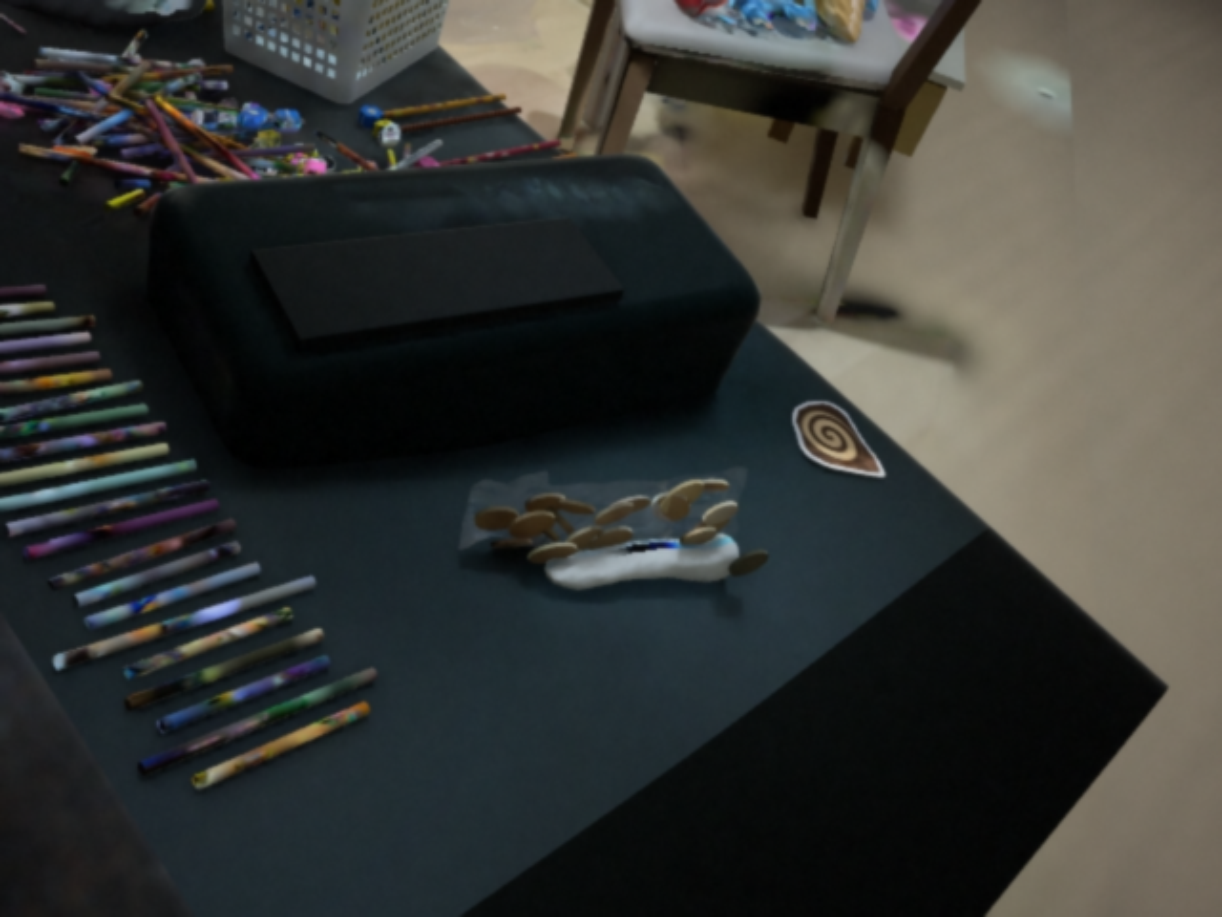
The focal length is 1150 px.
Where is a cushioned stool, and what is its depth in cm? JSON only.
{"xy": [863, 98], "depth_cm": 158.2}
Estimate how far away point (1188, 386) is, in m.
2.07
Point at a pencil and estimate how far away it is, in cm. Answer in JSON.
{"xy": [205, 486], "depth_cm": 74.1}
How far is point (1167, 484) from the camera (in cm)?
188.1
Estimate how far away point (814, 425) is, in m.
1.06
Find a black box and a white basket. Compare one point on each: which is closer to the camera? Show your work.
Black box: at (512, 335), depth ≈ 83.3 cm
White basket: at (281, 42), depth ≈ 117.2 cm
Compare the depths: 83.3 < 117.2
Closer: black box
